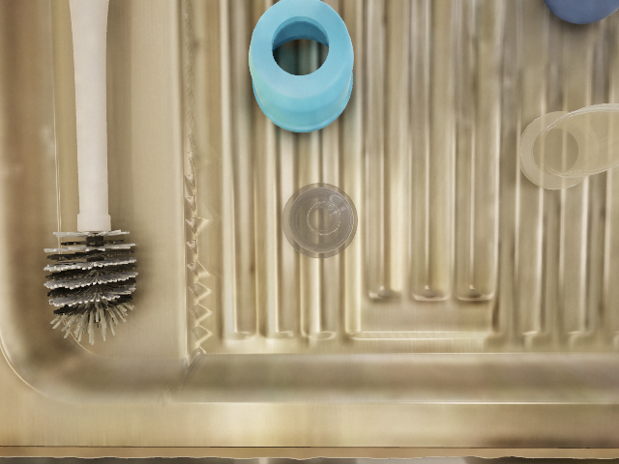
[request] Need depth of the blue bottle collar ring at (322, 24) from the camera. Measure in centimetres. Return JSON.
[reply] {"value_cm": 8.0}
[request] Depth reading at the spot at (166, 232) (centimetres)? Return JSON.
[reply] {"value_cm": 10.4}
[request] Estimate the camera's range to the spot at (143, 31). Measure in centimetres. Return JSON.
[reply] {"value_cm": 10.2}
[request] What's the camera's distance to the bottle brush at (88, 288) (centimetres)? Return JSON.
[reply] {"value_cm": 8.7}
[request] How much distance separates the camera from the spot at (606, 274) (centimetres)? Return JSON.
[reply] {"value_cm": 10.5}
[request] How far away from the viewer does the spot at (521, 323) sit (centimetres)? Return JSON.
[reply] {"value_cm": 10.6}
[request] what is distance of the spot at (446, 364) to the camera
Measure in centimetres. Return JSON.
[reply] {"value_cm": 10.3}
